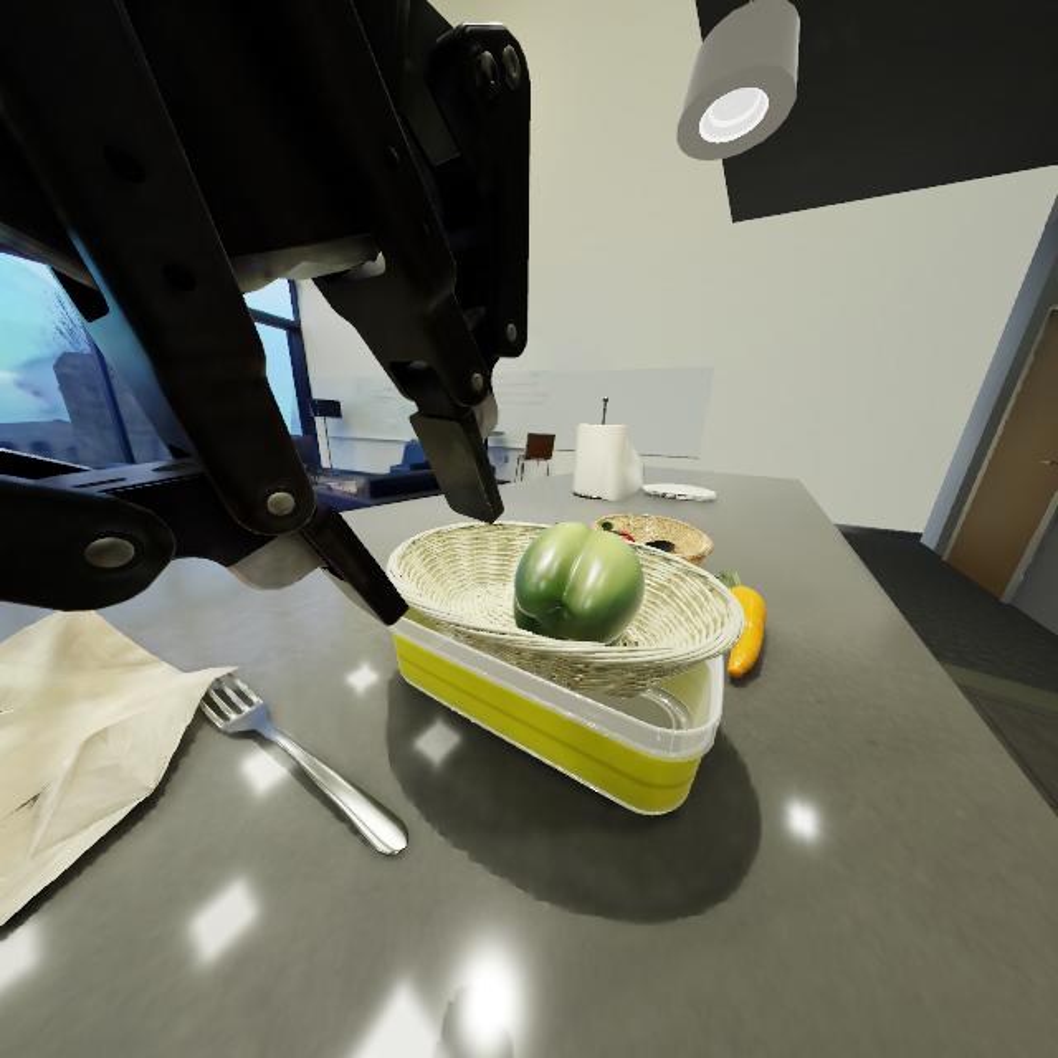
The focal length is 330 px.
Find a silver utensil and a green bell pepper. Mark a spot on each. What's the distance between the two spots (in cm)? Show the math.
Silver utensil: at (386, 829), depth: about 16.5 cm
Green bell pepper: at (592, 569), depth: about 17.6 cm
Offset in the image plane: about 16.7 cm
Depth offset = 17.6 - 16.5 = 1.1 cm
Total distance = sqrt(offset in the image plane^2 + depth offset^2) = sqrt(16.7^2 + 1.1^2) = 16.7 cm
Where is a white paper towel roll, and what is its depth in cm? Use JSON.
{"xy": [605, 465], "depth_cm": 97.3}
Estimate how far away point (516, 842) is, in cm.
16.4
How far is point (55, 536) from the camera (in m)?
0.04
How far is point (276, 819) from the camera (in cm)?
17.1
